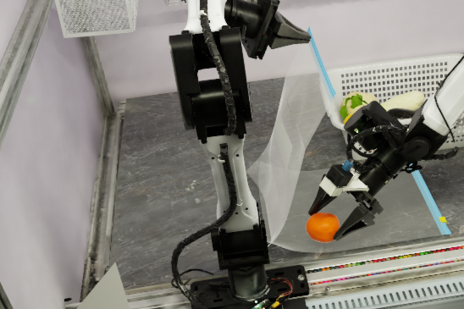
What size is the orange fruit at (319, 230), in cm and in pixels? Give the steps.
Actual size ≈ 5.5 cm
Edges: (315, 240), (328, 213)
Size in pixels = √((328 - 315)² + (240 - 213)²) = 30 px
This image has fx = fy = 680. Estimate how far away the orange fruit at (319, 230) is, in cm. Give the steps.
Depth = focal length × actual size / size in pixels = 680 × 5.5 / 30 = 124.7 cm
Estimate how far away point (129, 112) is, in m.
1.678
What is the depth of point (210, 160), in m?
0.959
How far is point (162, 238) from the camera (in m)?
1.296
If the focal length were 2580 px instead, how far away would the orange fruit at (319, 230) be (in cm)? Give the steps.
Depth = focal length × actual size / size in pixels = 2580 × 5.5 / 30 = 473.0 cm
